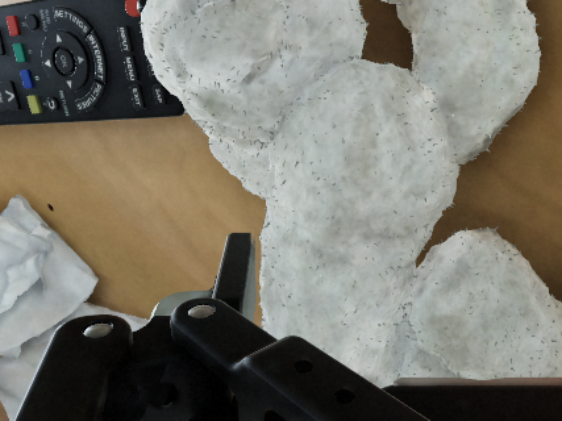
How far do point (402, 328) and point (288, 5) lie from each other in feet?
0.364

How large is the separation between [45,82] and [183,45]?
5.11 inches

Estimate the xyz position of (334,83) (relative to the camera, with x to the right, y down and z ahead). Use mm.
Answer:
(14, -33, 149)

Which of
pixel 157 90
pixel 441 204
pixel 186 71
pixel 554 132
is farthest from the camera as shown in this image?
pixel 157 90

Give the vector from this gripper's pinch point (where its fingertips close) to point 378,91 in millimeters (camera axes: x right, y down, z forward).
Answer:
(-12, -40, -25)

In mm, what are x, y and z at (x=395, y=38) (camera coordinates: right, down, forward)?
(40, -60, 201)

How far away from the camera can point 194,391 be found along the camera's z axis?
4.40 inches

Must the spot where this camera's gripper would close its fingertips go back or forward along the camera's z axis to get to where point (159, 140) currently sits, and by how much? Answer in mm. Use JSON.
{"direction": "forward", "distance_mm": 91}

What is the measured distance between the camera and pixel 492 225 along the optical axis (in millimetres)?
208

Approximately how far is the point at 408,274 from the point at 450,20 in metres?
0.074

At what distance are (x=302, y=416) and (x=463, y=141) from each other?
10.9 cm

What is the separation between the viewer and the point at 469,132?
165mm

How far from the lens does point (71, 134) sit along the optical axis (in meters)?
0.282

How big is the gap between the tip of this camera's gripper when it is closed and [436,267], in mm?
15

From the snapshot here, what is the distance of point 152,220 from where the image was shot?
0.279 m

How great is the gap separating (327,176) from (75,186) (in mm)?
184

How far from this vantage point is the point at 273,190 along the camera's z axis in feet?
0.555

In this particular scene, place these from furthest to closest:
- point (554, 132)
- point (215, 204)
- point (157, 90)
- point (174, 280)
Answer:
point (174, 280) → point (215, 204) → point (157, 90) → point (554, 132)

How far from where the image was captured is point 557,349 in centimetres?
17.4

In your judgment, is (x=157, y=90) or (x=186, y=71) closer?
(x=186, y=71)

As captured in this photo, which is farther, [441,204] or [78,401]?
[441,204]

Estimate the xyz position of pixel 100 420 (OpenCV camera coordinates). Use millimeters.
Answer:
(-28, 33, 92)

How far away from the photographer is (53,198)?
0.993 feet

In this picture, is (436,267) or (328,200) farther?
(436,267)

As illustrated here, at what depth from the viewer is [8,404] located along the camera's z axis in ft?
0.974

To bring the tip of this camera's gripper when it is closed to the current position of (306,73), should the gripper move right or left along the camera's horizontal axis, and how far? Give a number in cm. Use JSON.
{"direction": "left", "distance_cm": 3.0}

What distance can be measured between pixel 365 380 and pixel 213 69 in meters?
0.084
